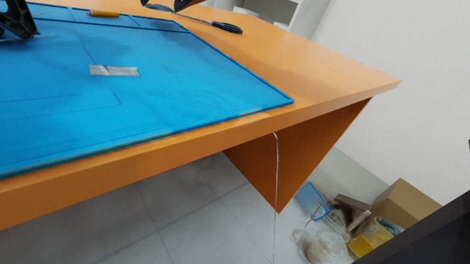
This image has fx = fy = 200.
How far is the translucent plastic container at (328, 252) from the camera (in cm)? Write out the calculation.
Physical size ≈ 10.1 cm
Opposite edges: (317, 256), (335, 238)
Apparent size = sqrt((335 - 317)^2 + (256 - 238)^2) = 25 px
Distance = focal length * physical size / apparent size = 200 * 10.1 / 25 = 80.8 cm
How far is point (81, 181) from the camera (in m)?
0.104
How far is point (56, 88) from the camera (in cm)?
14.2
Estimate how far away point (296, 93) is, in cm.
26.1
